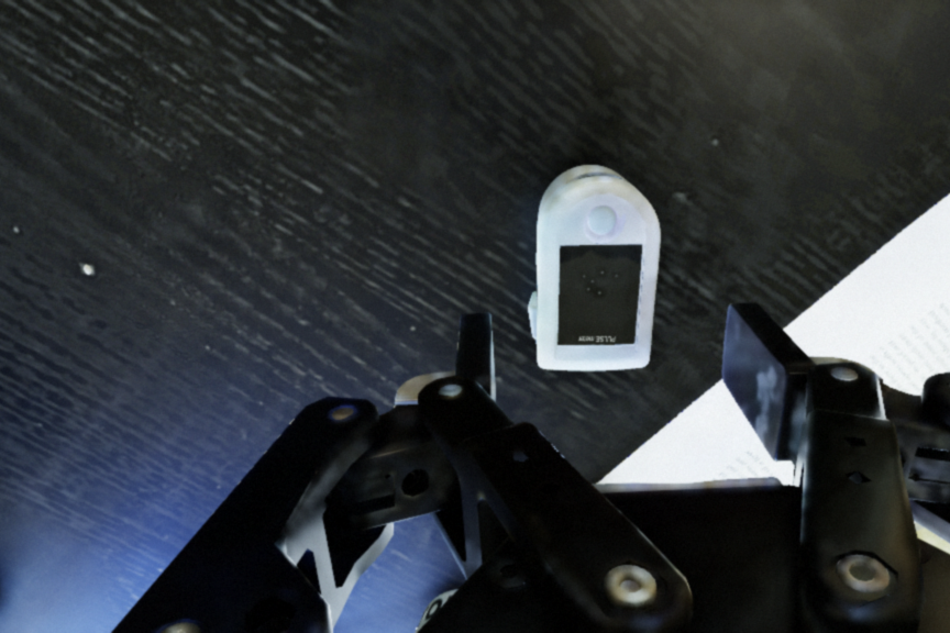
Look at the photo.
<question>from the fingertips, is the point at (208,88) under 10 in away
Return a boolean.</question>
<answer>True</answer>
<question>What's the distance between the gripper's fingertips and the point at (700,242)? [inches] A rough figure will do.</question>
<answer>3 in.</answer>
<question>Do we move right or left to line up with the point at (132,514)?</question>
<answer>Left.</answer>
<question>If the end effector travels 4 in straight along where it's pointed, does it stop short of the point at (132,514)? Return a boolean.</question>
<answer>False</answer>
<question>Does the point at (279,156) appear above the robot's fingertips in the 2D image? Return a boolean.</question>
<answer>True.</answer>
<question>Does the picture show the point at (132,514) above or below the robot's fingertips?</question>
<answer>Below.</answer>
